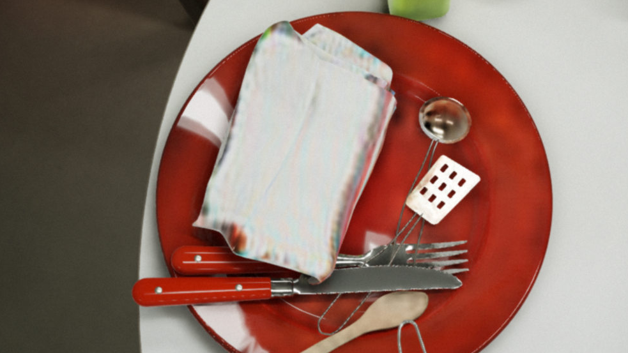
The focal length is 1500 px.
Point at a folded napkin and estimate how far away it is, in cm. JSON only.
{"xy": [280, 123], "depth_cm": 96.6}
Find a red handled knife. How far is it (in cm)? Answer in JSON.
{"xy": [359, 275], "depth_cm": 96.4}
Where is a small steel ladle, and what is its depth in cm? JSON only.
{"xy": [439, 120], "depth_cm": 100.3}
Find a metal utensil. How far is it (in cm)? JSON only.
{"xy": [430, 212], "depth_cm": 98.5}
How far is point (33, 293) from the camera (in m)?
1.72
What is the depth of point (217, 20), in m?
1.02
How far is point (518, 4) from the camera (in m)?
1.03
